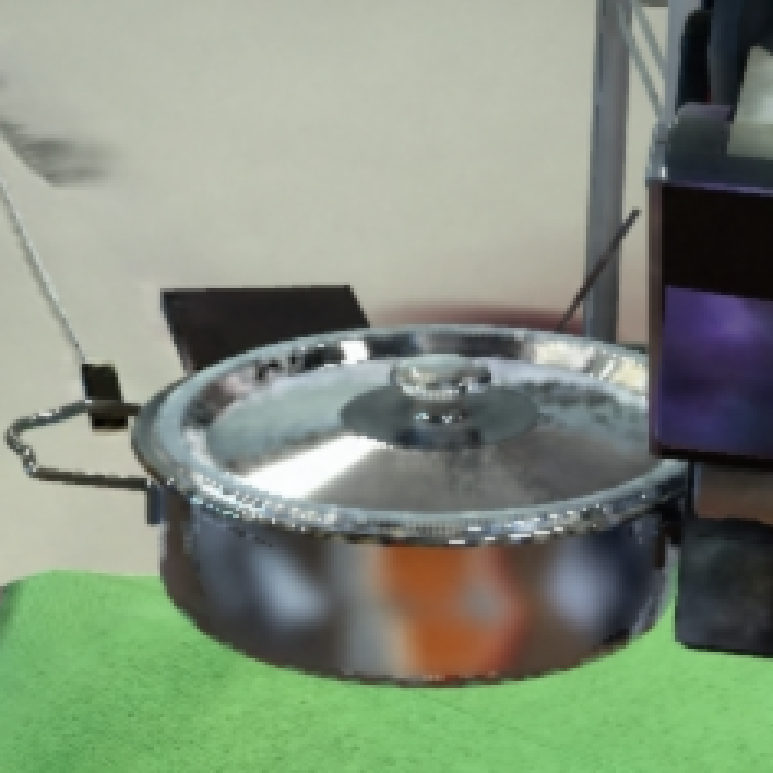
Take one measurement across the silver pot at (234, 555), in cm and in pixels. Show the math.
True size ~ 11.0 cm
Edge pixels: (26, 469), (657, 619)
Size in pixels = sqrt((657 - 26)**2 + (619 - 469)**2) = 649 px
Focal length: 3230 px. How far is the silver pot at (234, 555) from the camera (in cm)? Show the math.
Distance = focal length * true size / size in pixels = 3230 * 11.0 / 649 = 54.7 cm
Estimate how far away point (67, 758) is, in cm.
76.7
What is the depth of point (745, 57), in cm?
48.8
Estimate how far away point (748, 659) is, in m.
0.862
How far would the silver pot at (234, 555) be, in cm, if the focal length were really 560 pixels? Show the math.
Distance = focal length * true size / size in pixels = 560 * 11.0 / 649 = 9.5 cm
